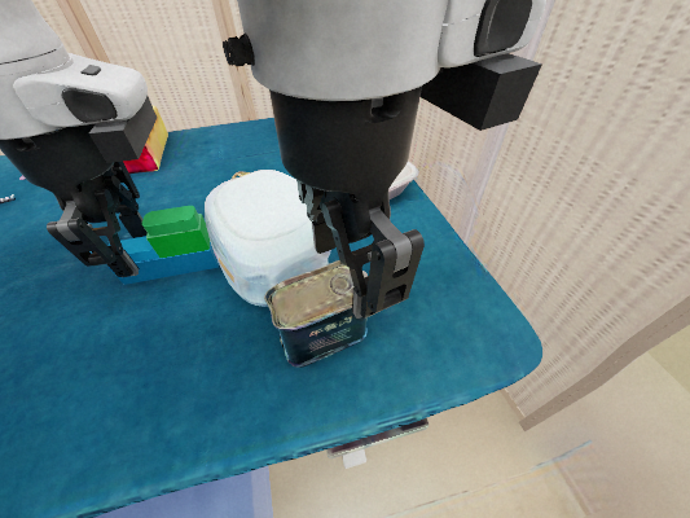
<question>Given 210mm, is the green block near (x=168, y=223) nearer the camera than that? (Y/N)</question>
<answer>N</answer>
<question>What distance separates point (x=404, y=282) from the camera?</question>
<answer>175mm</answer>
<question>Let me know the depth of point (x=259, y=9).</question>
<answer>99mm</answer>
